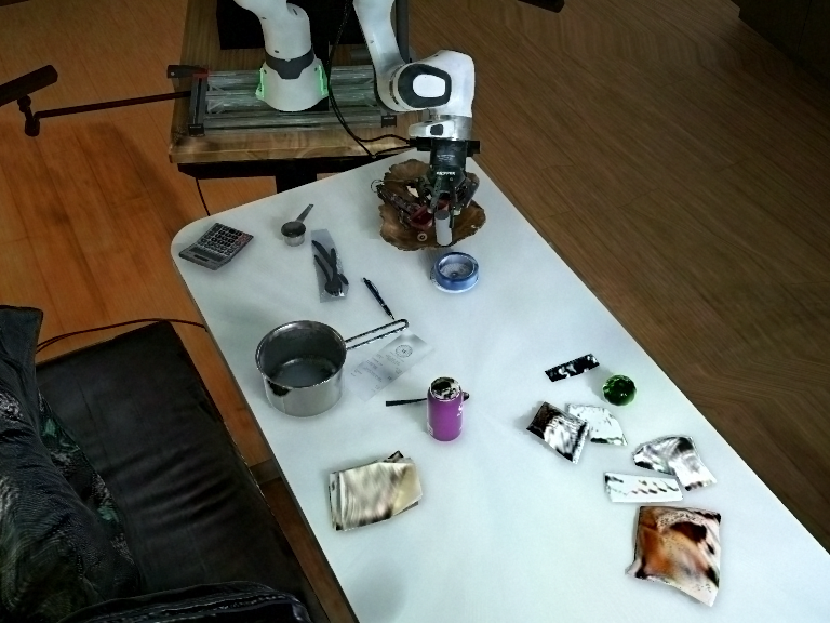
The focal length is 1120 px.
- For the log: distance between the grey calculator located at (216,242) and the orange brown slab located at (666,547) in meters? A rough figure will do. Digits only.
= 1.2
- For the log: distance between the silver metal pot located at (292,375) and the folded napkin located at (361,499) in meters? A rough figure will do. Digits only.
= 0.3
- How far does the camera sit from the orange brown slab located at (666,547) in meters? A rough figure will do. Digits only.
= 1.9
